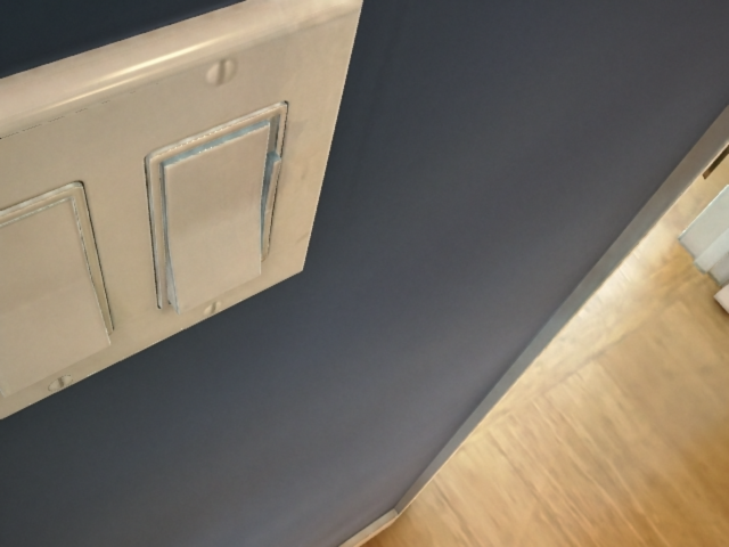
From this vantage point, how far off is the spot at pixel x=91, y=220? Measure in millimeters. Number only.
165
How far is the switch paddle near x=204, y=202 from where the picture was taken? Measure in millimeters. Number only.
181
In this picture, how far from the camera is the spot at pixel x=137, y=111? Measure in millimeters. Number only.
146
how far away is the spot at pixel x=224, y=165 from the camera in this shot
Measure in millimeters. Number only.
174
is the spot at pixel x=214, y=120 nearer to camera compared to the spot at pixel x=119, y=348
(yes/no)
Yes.
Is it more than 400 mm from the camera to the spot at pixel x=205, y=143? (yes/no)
No.
